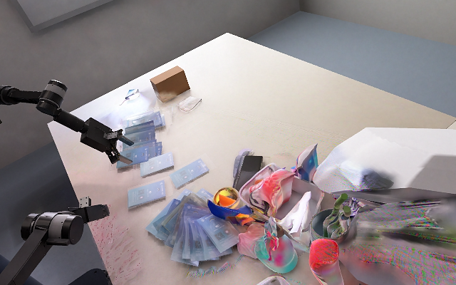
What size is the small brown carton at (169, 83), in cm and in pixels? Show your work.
Physical size ≈ 17.5 cm
Edge pixels: (154, 92), (185, 76)
Apparent size = √((185 - 154)² + (92 - 76)²) = 35 px
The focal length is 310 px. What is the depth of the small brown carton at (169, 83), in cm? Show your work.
Distance from the camera = focal length × physical size / apparent size = 310 × 17.5 / 35 = 155.0 cm
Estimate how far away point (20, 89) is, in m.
2.579
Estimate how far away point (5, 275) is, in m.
0.541
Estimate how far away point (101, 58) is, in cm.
283.1
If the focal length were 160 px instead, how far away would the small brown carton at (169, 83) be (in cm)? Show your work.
Distance from the camera = focal length × physical size / apparent size = 160 × 17.5 / 35 = 80.0 cm
